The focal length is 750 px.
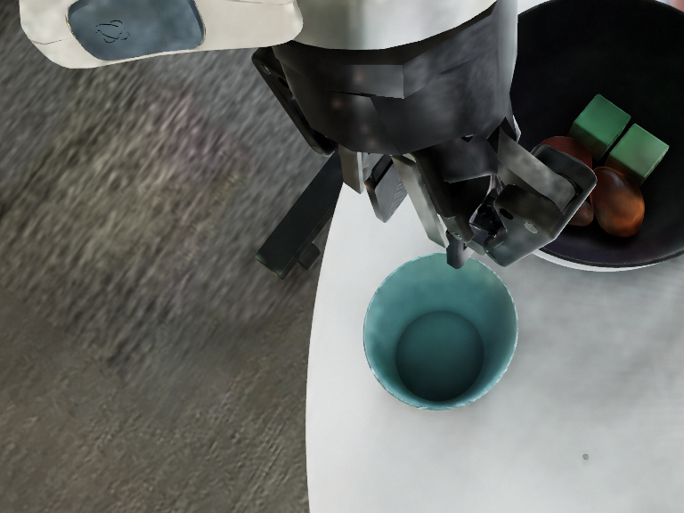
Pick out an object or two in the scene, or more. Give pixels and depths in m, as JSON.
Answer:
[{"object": "green block", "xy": [607, 116], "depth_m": 0.450}, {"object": "teal cup", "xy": [449, 313], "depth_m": 0.455}]

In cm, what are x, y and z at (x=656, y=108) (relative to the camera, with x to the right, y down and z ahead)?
(20.0, -9.4, 46.8)

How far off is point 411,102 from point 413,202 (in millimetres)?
78

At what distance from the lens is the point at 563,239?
0.46 metres

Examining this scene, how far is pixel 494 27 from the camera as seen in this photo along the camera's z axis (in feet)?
0.63

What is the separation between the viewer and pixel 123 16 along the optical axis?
0.17 m

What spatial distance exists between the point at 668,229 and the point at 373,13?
13.20 inches

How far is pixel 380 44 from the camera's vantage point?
0.569 ft

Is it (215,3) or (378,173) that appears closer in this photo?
(215,3)

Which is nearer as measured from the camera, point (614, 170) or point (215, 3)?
point (215, 3)

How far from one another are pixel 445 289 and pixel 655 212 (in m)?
0.14

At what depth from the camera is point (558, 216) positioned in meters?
0.24

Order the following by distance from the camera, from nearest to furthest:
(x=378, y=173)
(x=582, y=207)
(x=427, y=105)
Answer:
(x=427, y=105) → (x=378, y=173) → (x=582, y=207)

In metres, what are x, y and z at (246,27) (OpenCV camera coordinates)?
(-0.022, -0.053, 0.174)

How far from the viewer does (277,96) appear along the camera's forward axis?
30.7 centimetres

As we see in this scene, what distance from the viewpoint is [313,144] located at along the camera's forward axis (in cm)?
32.3

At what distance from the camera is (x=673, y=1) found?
488 mm

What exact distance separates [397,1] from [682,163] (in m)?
0.35
